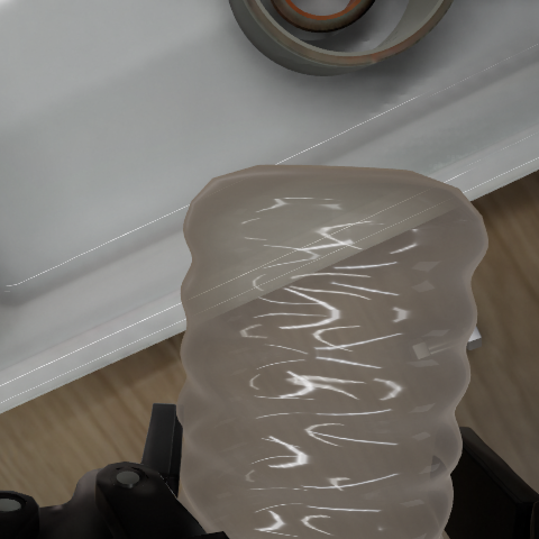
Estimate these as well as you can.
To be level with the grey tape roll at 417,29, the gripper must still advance 104 mm.
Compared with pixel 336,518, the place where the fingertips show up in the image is higher.
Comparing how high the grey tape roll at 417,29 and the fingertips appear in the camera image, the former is higher.
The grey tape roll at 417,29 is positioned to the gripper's right.
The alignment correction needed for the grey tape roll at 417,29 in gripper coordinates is 55 mm to the right and 115 mm up.
